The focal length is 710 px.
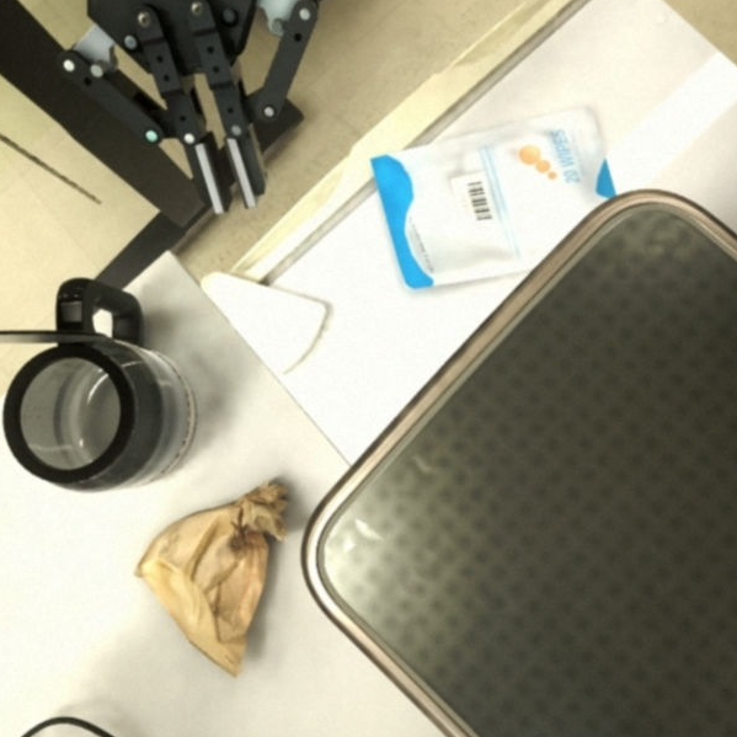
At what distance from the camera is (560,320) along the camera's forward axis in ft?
0.843

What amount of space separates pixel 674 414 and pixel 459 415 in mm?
73

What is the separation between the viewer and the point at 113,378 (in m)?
0.624

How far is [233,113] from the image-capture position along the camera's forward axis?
0.346 meters

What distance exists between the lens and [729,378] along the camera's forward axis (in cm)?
25.0

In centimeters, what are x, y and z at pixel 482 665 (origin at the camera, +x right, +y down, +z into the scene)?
(3.9, 10.1, 24.9)

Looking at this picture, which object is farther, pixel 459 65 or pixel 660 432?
pixel 459 65

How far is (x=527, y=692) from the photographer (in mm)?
247

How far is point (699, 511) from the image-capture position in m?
0.247

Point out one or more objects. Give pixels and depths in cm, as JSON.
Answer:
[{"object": "crumpled brown paper bag", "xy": [223, 560], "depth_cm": 69.1}, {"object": "glass coffee pot", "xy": [128, 425], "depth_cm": 61.9}, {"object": "cream panel", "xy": [326, 195], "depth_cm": 67.3}]

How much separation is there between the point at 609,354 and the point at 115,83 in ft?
0.864

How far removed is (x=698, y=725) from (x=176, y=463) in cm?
58.6

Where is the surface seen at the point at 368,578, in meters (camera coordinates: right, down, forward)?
(0.000, 0.075, 0.254)

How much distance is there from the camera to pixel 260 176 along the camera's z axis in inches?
14.62

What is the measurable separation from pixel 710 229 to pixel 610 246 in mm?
35

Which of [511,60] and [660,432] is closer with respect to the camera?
[660,432]

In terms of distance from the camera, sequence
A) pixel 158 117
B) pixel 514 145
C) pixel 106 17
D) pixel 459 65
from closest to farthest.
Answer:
pixel 106 17, pixel 158 117, pixel 514 145, pixel 459 65

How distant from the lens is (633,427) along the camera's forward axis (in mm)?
252
